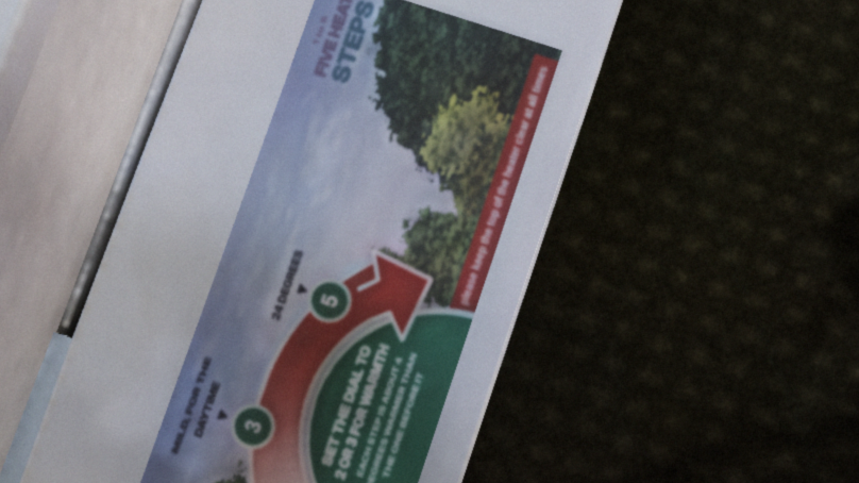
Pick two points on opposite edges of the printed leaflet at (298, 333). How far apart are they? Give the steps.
Actual size ~ 7.6 cm
Opposite edges: (205, 302), (450, 384)
Size in pixels = sqrt((450 - 205)**2 + (384 - 302)**2) = 258 px
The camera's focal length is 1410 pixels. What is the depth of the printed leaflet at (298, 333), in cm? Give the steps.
Distance = focal length * actual size / size in pixels = 1410 * 7.6 / 258 = 41.5 cm
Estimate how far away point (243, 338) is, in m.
0.416
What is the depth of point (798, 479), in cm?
98.8
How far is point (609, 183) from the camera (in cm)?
103.0
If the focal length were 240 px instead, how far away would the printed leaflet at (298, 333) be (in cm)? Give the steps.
Distance = focal length * actual size / size in pixels = 240 * 7.6 / 258 = 7.1 cm
